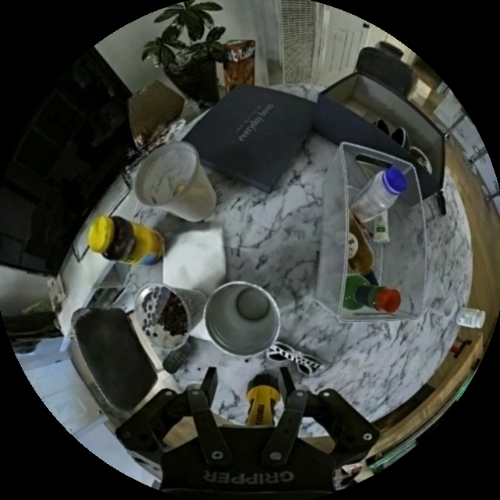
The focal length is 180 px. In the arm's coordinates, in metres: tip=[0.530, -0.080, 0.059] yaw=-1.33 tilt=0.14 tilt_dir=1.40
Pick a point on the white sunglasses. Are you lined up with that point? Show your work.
White sunglasses: pixel (310, 368)
Where the gripper would land: (255, 345)
Offset right in the picture ~ 0.097 m
Offset up in the picture ~ -0.089 m
Picture right, in the arm's axes = (cos(yaw), sin(yaw)) = (cos(-1.33), sin(-1.33)) = (0.238, -0.971)
Picture up, in the arm's axes = (-sin(yaw), cos(yaw)) = (0.971, 0.238)
Move = offset right * picture right + offset up * picture up = 0.097 * (0.238, -0.971) + (-0.089) * (0.971, 0.238) = (-0.063, -0.115) m
Goal = tip + move = (0.530, -0.080) + (-0.063, -0.115) = (0.467, -0.195) m
Length of the move = sqrt((-0.063)**2 + (-0.115)**2) = 0.131 m
Lined up (within 0.02 m)? 0.131 >= 0.02, so no
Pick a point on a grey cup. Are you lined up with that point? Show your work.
Grey cup: pixel (252, 314)
Where the gripper would land: (255, 345)
Offset right in the picture ~ -0.016 m
Offset up in the picture ~ 0.020 m
Picture right, in the arm's axes = (cos(yaw), sin(yaw)) = (cos(-1.33), sin(-1.33)) = (0.238, -0.971)
Picture up, in the arm's axes = (-sin(yaw), cos(yaw)) = (0.971, 0.238)
Move = offset right * picture right + offset up * picture up = -0.016 * (0.238, -0.971) + 0.020 * (0.971, 0.238) = (0.016, 0.020) m
Goal = tip + move = (0.530, -0.080) + (0.016, 0.020) = (0.546, -0.060) m
Length of the move = sqrt(0.016**2 + 0.020**2) = 0.026 m
Lined up (within 0.02 m)? 0.026 >= 0.02, so no
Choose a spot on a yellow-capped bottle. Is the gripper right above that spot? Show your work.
Yellow-capped bottle: pixel (132, 234)
Where the gripper would land: (255, 345)
Offset right in the picture ~ -0.209 m
Offset up in the picture ~ 0.157 m
Picture right, in the arm's axes = (cos(yaw), sin(yaw)) = (cos(-1.33), sin(-1.33)) = (0.238, -0.971)
Picture up, in the arm's axes = (-sin(yaw), cos(yaw)) = (0.971, 0.238)
Move = offset right * picture right + offset up * picture up = -0.209 * (0.238, -0.971) + 0.157 * (0.971, 0.238) = (0.103, 0.240) m
Goal = tip + move = (0.530, -0.080) + (0.103, 0.240) = (0.633, 0.160) m
Length of the move = sqrt(0.103**2 + 0.240**2) = 0.261 m
Lined up (within 0.02 m)? 0.261 >= 0.02, so no
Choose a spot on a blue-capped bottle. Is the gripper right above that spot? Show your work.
Blue-capped bottle: pixel (375, 202)
Where the gripper would land: (255, 345)
Offset right in the picture ~ 0.186 m
Offset up in the picture ~ 0.198 m
Picture right, in the arm's axes = (cos(yaw), sin(yaw)) = (cos(-1.33), sin(-1.33)) = (0.238, -0.971)
Picture up, in the arm's axes = (-sin(yaw), cos(yaw)) = (0.971, 0.238)
Move = offset right * picture right + offset up * picture up = 0.186 * (0.238, -0.971) + 0.198 * (0.971, 0.238) = (0.237, -0.133) m
Goal = tip + move = (0.530, -0.080) + (0.237, -0.133) = (0.767, -0.213) m
Length of the move = sqrt(0.237**2 + (-0.133)**2) = 0.272 m
Lined up (within 0.02 m)? 0.272 >= 0.02, so no
